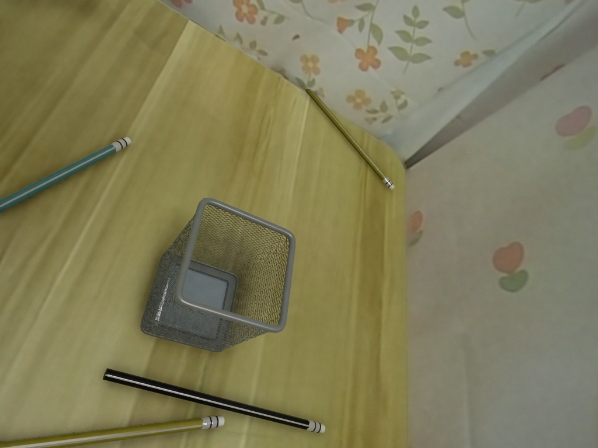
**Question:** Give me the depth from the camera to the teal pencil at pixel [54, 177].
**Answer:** about 31.5 centimeters

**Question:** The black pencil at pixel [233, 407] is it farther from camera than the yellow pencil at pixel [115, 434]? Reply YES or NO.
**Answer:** YES

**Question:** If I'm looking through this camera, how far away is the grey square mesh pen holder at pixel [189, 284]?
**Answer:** about 34.3 centimeters

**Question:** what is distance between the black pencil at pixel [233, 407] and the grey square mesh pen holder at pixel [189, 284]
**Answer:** about 10.1 centimeters

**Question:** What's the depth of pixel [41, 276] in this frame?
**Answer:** about 29.0 centimeters

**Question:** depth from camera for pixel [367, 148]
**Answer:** about 56.4 centimeters

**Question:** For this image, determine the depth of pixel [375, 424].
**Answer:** about 39.0 centimeters

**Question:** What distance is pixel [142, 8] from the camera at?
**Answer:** about 44.4 centimeters

